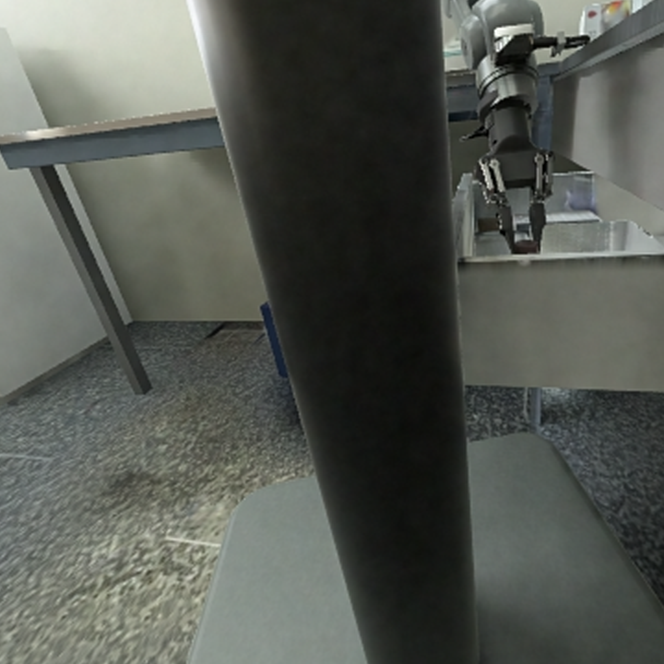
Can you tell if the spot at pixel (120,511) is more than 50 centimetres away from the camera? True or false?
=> true
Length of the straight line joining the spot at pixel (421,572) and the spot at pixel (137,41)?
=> 190.4 centimetres
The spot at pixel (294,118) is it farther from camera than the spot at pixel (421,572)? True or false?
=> false
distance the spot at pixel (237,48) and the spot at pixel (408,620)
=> 41.8 centimetres
